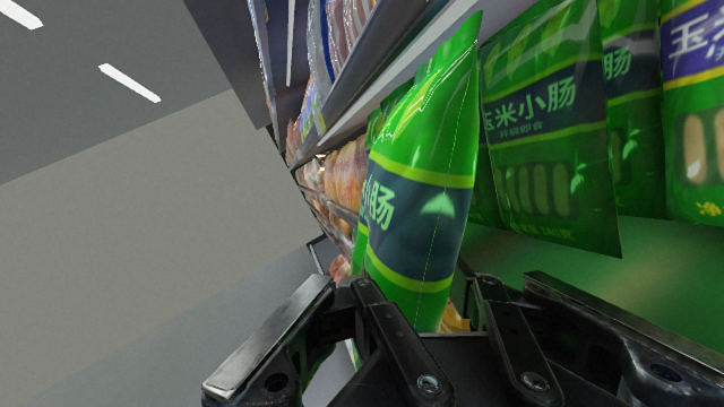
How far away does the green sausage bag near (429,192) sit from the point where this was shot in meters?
0.098 m
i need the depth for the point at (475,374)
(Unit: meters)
0.077 m
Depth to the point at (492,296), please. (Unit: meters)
0.109 m
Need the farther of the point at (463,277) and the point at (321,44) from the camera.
The point at (321,44)
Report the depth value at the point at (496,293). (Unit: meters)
0.112 m
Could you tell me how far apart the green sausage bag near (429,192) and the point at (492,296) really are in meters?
0.050 m
